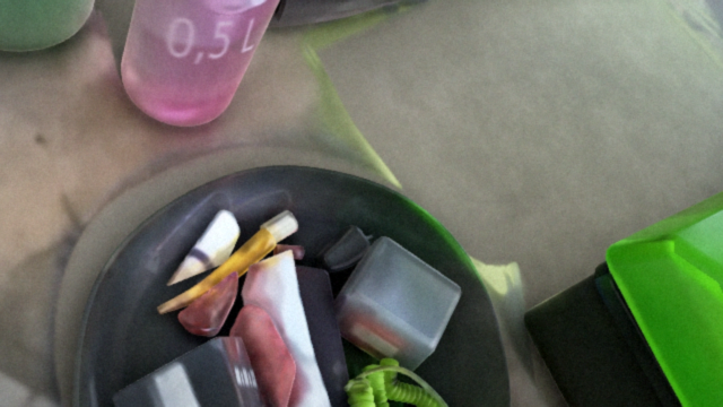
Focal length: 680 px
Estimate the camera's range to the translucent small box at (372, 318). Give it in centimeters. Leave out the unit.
35.0
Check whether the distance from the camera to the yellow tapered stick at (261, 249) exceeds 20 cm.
yes
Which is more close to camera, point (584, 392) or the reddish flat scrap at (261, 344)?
reddish flat scrap at (261, 344)
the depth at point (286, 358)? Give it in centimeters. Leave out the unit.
31.6
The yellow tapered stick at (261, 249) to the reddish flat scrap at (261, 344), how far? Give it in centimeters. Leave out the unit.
5.7
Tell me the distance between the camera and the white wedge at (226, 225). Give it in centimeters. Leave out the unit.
35.4
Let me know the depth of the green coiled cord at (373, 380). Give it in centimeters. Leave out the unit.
35.0
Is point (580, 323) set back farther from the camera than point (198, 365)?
yes
